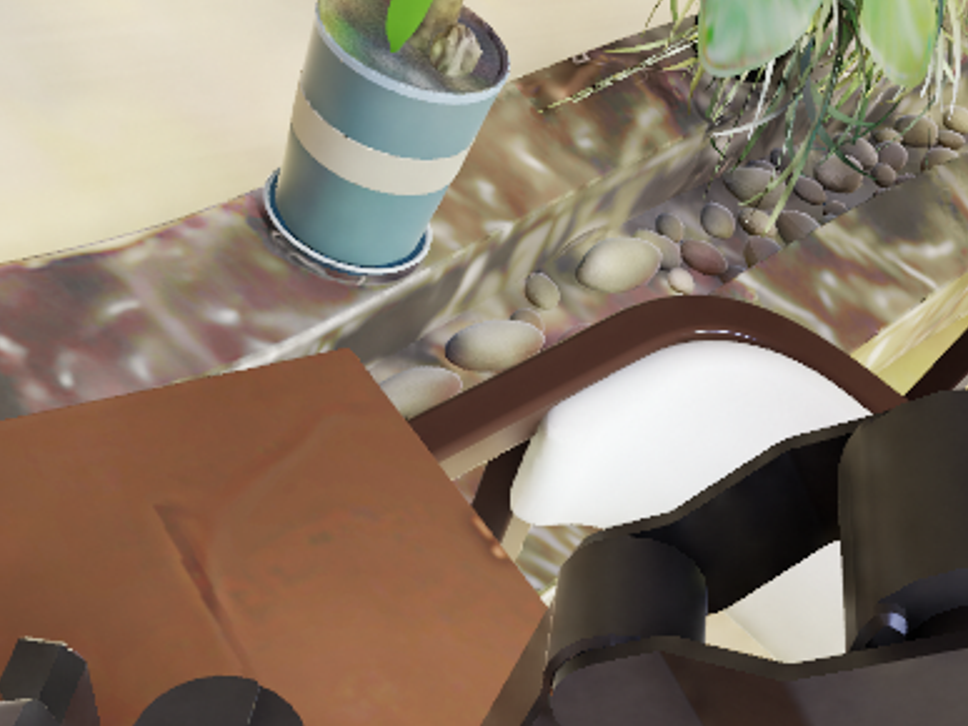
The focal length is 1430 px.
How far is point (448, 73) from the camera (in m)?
1.627
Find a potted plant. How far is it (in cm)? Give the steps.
Location: (363, 136)
Edge pixels: (298, 88), (475, 138)
Size in pixels = sqrt((475 - 298)**2 + (138 - 88)**2) = 184 px
True size ~ 21.6 cm
Depth = focal length * true size / size in pixels = 1430 * 21.6 / 184 = 167.9 cm
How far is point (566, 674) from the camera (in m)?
0.352
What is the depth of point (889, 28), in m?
1.555
